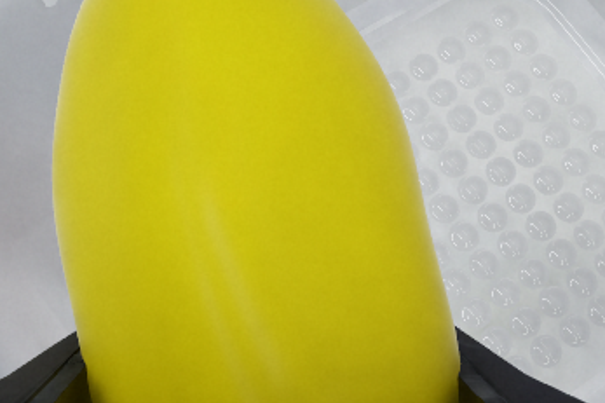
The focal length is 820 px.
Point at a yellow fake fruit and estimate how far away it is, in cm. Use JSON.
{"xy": [213, 68], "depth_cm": 11.0}
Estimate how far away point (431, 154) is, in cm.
40.8
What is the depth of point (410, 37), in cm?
42.3
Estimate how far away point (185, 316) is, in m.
0.098
